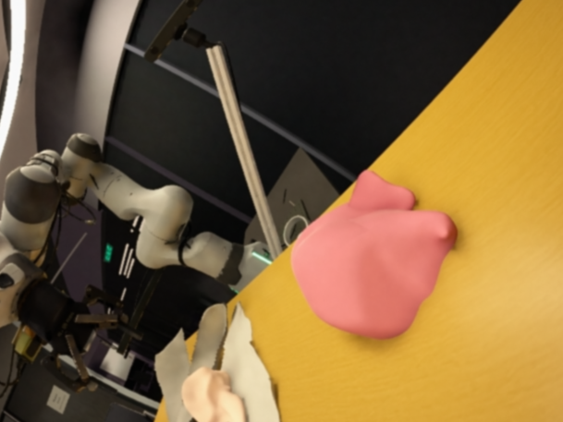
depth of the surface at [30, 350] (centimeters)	25
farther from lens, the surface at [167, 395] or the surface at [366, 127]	surface at [366, 127]
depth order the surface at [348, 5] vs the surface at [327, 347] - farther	surface at [348, 5]
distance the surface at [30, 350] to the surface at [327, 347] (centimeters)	43
